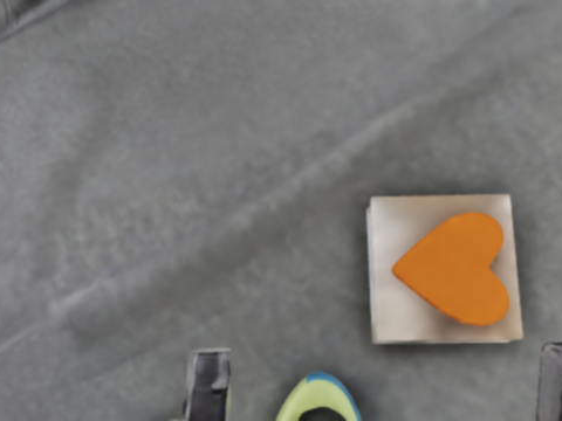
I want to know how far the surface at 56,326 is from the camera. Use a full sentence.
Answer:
The surface at 56,326 is at a depth of 26.3 centimetres.
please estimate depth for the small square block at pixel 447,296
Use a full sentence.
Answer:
In this image, the depth of the small square block at pixel 447,296 is roughly 24.3 centimetres.
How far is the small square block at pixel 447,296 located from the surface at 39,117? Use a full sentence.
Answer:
Taking depth into account, the small square block at pixel 447,296 and the surface at 39,117 are 17.1 centimetres apart.
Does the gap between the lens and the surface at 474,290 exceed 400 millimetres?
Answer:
nope
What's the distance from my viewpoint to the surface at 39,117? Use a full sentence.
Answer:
In camera coordinates, the surface at 39,117 has a depth of 28.4 centimetres.
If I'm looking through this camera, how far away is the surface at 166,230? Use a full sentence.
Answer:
From the lens, the surface at 166,230 is about 27.5 centimetres away.
